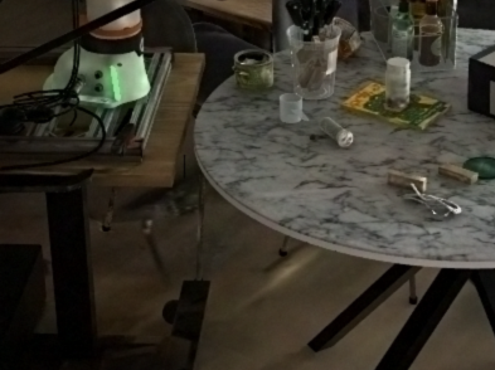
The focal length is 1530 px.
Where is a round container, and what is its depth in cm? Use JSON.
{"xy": [252, 82], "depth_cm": 326.3}
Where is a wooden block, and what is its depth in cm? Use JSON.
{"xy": [394, 179], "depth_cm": 287.5}
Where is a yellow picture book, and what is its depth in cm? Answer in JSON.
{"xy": [427, 110], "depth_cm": 316.5}
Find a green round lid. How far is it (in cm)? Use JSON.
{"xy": [491, 173], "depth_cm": 292.1}
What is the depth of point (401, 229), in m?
2.736
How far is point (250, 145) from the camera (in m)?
3.038
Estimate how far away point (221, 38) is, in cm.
422.8
